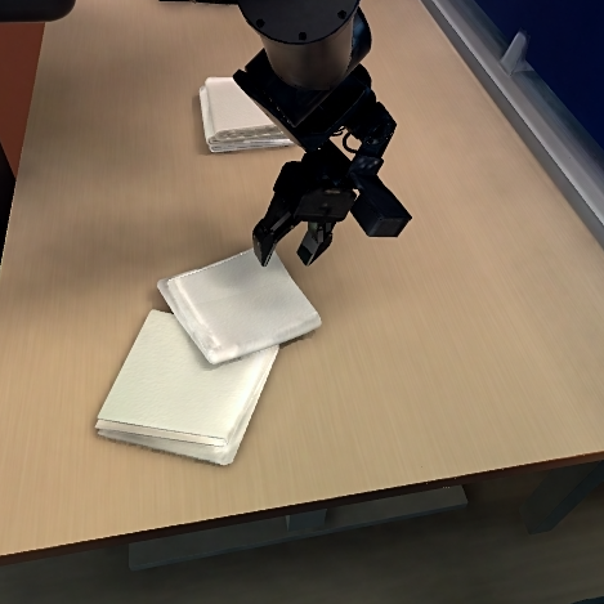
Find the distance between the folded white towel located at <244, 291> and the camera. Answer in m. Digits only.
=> 0.778
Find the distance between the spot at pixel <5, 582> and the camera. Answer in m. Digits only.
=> 1.253
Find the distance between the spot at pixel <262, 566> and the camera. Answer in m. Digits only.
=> 1.293
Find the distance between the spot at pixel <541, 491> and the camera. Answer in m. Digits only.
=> 1.272
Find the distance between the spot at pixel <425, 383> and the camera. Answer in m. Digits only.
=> 0.729
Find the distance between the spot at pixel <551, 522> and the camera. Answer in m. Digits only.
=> 1.304
